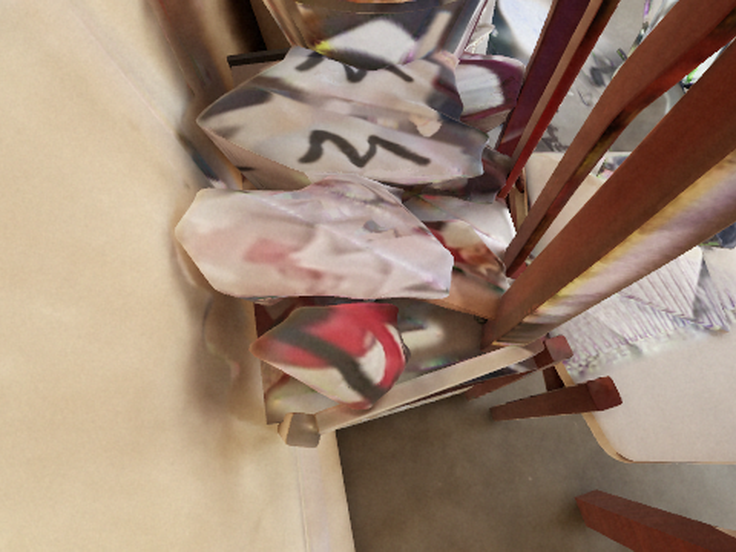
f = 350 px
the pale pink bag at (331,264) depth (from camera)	0.30 m.
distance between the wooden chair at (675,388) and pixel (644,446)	0.09 m.
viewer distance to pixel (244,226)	0.33 m.
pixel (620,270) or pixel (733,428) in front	Pixel (620,270).
